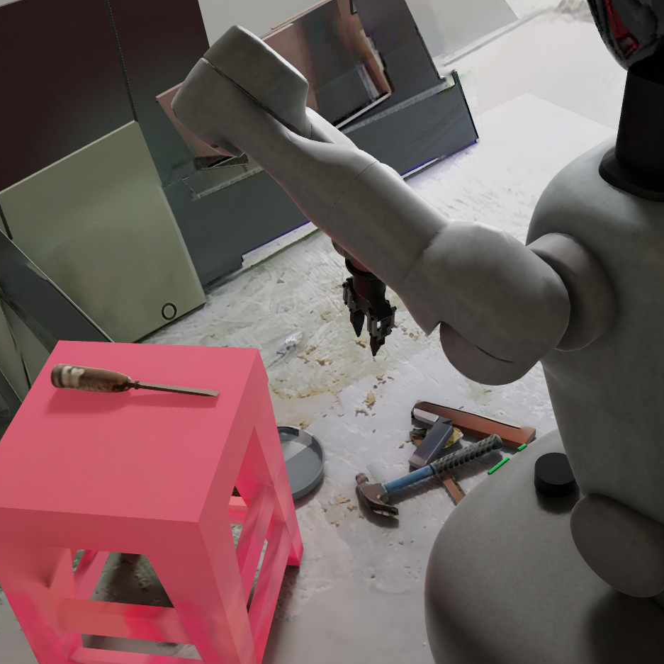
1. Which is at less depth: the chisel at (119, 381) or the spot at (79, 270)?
the chisel at (119, 381)
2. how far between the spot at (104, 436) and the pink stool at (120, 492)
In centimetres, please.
approximately 11 cm
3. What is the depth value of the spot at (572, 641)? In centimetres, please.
approximately 119 cm
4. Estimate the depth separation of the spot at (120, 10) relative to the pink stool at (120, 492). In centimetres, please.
approximately 104 cm
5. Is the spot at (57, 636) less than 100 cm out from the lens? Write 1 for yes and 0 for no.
0
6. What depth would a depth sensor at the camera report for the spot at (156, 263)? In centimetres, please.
approximately 212 cm
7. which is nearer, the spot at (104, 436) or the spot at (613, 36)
the spot at (613, 36)
